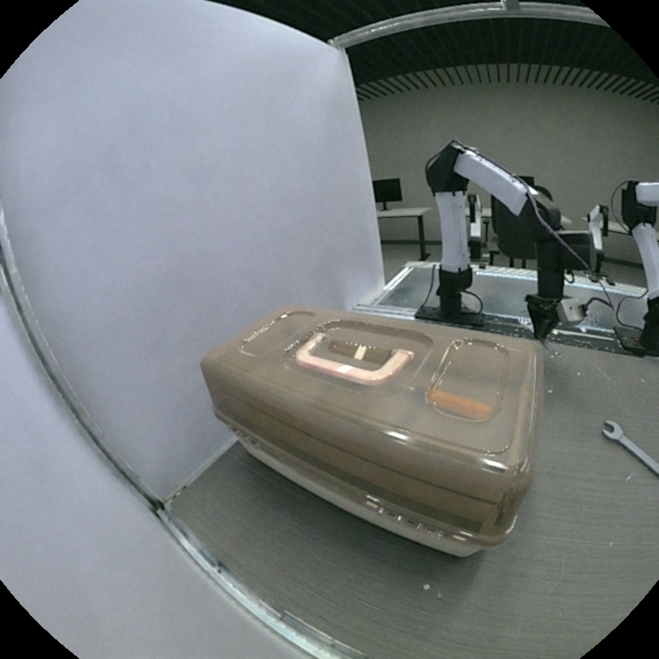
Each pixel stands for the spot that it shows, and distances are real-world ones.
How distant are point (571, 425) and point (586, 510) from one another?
0.556 ft

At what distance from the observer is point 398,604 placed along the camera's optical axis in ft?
0.68

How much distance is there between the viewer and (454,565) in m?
0.23

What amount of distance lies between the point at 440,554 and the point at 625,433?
1.316 feet

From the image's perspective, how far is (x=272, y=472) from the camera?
1.362 ft

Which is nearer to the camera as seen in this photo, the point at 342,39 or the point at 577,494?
the point at 577,494

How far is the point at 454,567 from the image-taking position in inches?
9.10

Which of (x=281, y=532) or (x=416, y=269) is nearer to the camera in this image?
(x=281, y=532)

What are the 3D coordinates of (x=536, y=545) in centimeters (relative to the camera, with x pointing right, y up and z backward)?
(25.9, -27.0, -21.5)

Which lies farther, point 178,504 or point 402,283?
point 402,283

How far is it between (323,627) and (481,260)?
4.483 feet

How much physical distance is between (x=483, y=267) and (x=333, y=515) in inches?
43.73

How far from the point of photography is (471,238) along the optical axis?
3.802 ft

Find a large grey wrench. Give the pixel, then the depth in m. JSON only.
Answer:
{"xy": [618, 434], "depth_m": 0.282}

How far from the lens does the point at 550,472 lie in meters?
0.30

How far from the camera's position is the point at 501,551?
0.23 metres

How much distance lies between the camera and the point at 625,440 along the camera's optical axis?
0.872ft

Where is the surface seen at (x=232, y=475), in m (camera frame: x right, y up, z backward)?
(-0.163, -0.245, -0.414)

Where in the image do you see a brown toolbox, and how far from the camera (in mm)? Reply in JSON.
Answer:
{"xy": [406, 409], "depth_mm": 222}
